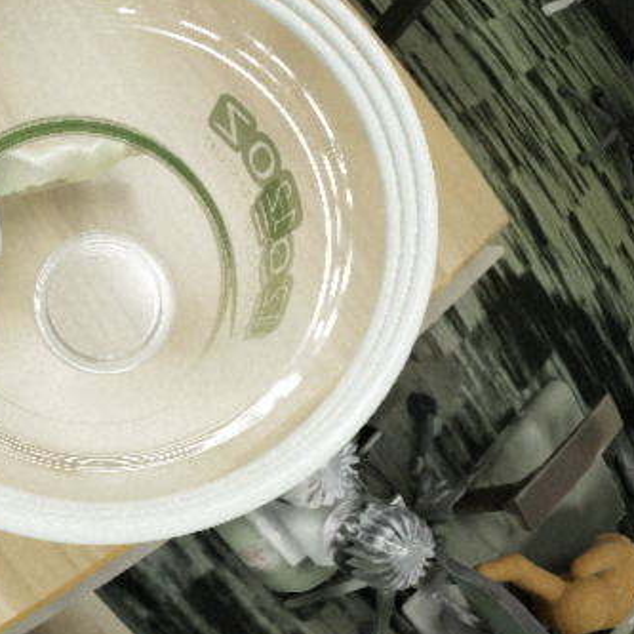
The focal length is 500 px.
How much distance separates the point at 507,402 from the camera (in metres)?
1.610

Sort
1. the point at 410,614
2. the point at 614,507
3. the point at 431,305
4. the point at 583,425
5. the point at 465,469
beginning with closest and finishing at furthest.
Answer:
the point at 431,305
the point at 583,425
the point at 410,614
the point at 614,507
the point at 465,469

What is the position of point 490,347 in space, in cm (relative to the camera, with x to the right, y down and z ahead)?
(57.7, 11.1, 161.4)

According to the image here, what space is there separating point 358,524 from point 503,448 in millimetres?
366

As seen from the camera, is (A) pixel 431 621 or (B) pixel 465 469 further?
(B) pixel 465 469

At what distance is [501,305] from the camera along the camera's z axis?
1.666m

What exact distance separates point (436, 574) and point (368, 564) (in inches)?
12.66

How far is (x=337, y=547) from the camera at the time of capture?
0.749 m

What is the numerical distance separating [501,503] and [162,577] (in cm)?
82.8

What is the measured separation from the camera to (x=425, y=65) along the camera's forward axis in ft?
5.700

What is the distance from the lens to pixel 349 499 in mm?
839

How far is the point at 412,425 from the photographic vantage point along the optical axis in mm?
1445

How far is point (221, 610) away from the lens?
1.140 meters

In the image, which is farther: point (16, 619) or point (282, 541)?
point (282, 541)

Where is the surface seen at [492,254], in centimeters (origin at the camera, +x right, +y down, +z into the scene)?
(9.3, -3.1, 25.4)

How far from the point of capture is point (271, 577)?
966 millimetres

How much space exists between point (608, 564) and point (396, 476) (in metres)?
0.684
